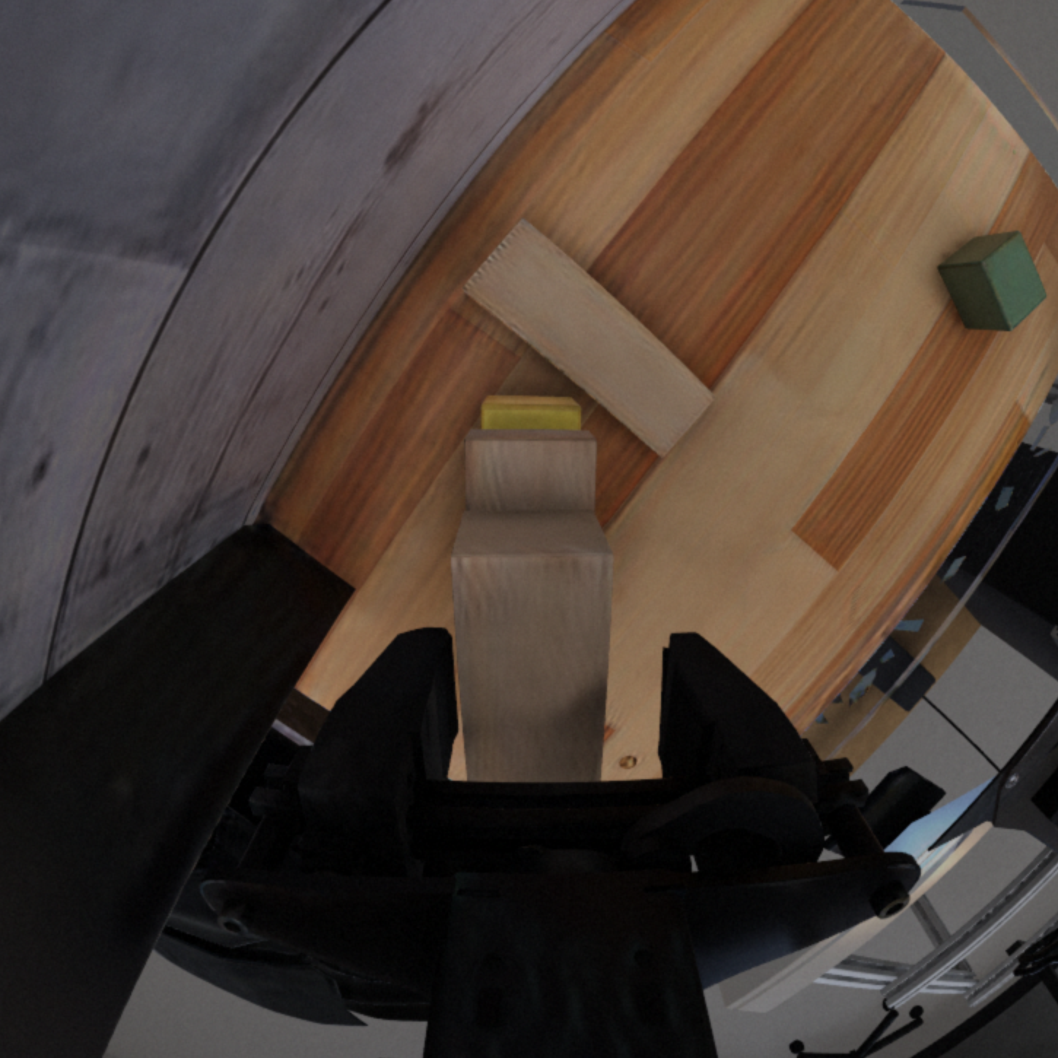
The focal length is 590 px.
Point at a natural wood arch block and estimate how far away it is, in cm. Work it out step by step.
Position in the image: (502, 581)
Edges: (456, 645), (609, 645)
Size in the image = 609 - 456 = 153 px
True size ≈ 2.8 cm
Distance = focal length * true size / size in the image = 590 * 2.8 / 153 = 10.8 cm
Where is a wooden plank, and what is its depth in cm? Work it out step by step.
Position in the image: (499, 470)
Edges: (465, 469), (595, 469)
Size in the image = 595 - 465 = 130 px
True size ≈ 2.8 cm
Distance = focal length * true size / size in the image = 590 * 2.8 / 130 = 12.7 cm
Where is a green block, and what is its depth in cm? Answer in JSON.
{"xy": [971, 276], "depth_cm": 16.7}
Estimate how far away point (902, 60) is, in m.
0.160
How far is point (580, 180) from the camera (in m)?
0.176
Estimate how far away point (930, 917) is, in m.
0.459
